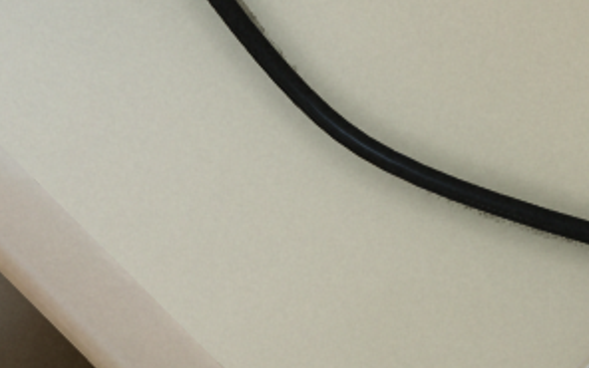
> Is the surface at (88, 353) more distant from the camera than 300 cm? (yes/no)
No
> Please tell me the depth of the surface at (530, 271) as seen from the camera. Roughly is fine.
The depth is 131 cm.
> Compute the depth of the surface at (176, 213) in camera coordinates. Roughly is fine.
Roughly 131 cm from the viewpoint.
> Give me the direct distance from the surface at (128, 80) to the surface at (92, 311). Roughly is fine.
Close to 7 cm.
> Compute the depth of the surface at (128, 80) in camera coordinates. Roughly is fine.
132 cm from the camera.
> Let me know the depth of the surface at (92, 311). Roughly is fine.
That's 131 cm.
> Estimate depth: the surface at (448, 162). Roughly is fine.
Depth: 131 cm.
